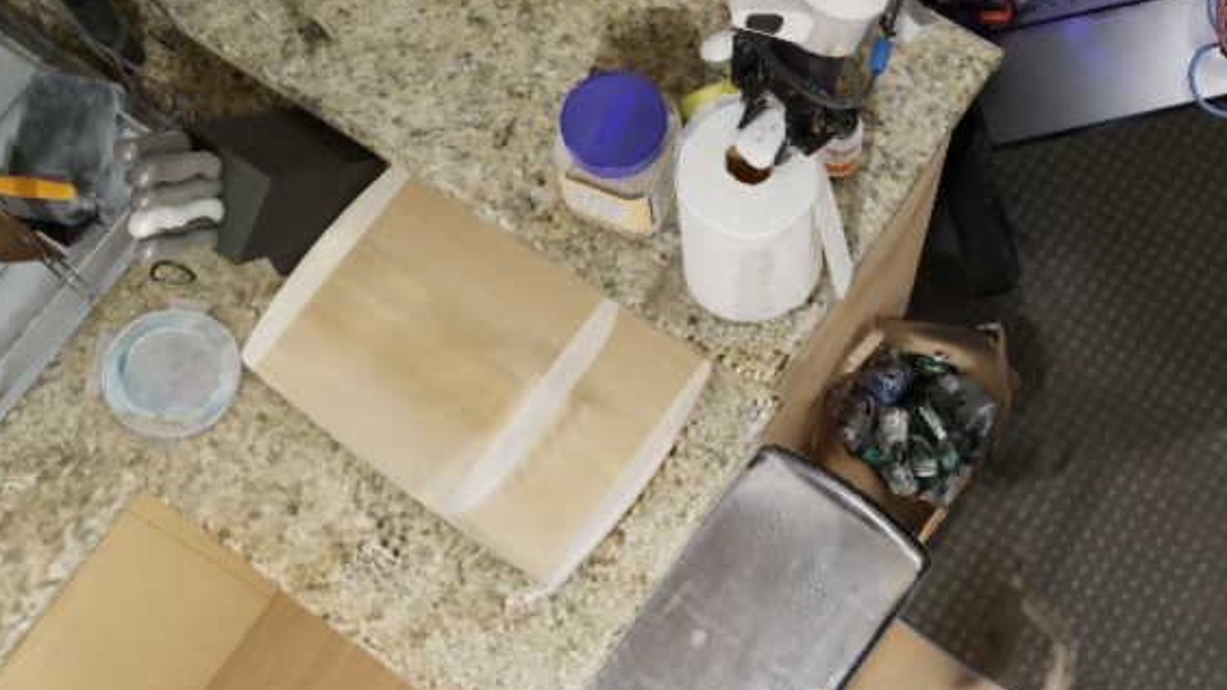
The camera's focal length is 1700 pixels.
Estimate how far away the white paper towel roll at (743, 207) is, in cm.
166.7
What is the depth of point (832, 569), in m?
2.10
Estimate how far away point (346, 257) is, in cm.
203.3
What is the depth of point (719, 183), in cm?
163.3
